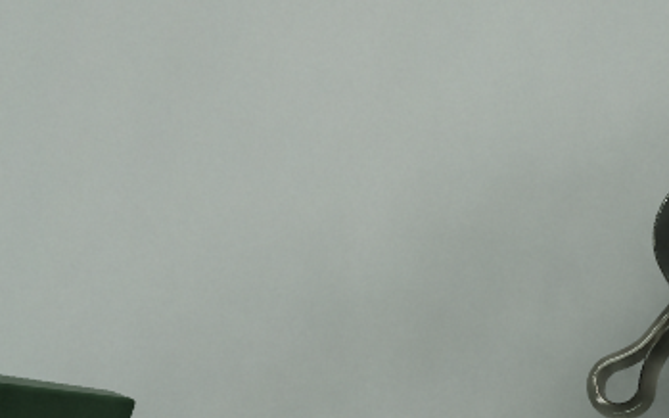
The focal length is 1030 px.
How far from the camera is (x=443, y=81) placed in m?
0.225

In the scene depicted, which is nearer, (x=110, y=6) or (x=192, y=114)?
(x=192, y=114)

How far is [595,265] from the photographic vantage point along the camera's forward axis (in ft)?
0.643

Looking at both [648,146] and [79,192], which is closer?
[648,146]

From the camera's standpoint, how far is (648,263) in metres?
0.191

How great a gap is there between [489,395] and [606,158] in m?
0.053

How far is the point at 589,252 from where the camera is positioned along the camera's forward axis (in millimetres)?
197

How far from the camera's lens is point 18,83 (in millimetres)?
283

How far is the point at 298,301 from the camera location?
222mm

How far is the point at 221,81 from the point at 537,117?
0.266ft

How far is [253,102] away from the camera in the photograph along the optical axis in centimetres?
24.6

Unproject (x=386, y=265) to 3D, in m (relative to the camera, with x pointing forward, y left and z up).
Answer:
(0.216, -0.011, -0.012)

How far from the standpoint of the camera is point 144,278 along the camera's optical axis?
9.54 inches

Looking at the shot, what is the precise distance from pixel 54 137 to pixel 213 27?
0.166 feet

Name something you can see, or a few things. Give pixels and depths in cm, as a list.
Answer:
- silver cotter pin (660,348): 12.5 cm

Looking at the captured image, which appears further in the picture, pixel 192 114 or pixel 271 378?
pixel 192 114

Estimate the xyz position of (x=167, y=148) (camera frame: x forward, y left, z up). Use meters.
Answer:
(0.253, 0.040, 0.014)

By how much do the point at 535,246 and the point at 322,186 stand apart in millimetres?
52
